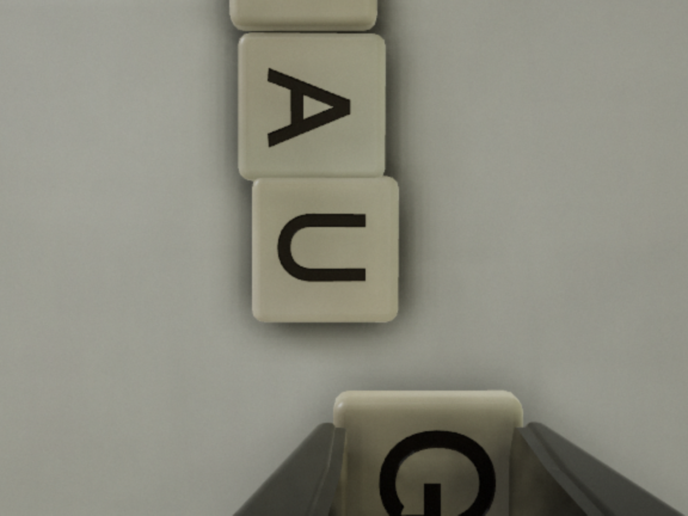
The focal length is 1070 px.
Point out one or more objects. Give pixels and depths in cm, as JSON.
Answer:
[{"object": "letter tile", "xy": [327, 80], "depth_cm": 13.6}]

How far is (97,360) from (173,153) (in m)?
0.03

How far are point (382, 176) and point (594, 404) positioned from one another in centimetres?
4.2

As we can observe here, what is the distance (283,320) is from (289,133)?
0.079 ft

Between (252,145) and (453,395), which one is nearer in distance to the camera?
(453,395)

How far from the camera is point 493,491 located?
4.14 inches

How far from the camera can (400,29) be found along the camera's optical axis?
14.1 centimetres

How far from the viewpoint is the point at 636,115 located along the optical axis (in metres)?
0.14

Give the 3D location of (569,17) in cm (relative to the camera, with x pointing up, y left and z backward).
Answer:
(3.2, -3.0, -14.1)

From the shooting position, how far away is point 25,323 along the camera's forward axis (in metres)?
0.14

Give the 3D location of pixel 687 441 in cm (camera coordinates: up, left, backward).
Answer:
(-2.5, -4.6, -14.3)

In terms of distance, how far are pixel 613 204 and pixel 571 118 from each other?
0.01 metres

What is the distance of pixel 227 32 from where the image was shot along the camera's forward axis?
5.56 inches

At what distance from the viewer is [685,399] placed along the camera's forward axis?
143 mm

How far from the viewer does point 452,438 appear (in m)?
0.10

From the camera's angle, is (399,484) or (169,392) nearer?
(399,484)

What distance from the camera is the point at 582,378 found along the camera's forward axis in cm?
14.3
